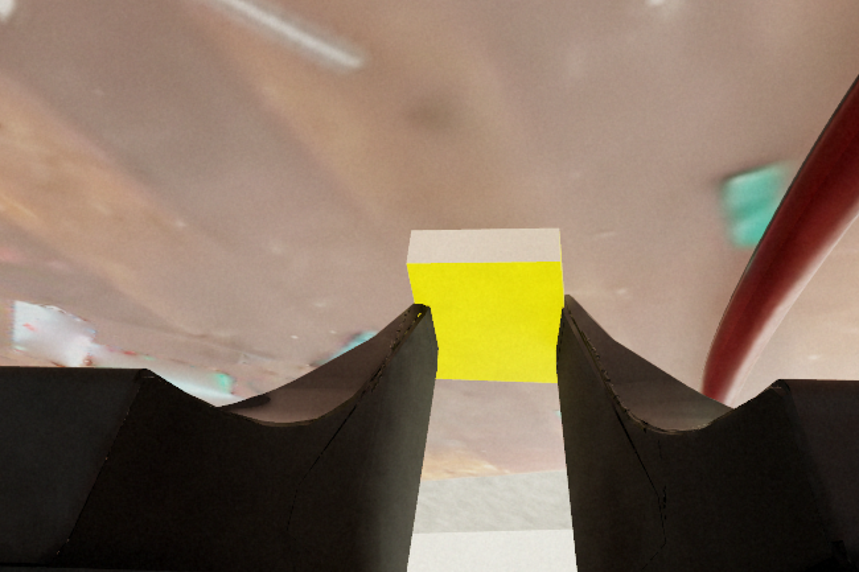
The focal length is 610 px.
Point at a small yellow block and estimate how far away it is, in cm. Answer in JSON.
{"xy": [489, 301], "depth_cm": 13.4}
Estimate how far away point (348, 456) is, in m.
0.08
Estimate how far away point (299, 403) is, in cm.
7.8
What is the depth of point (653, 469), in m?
0.06
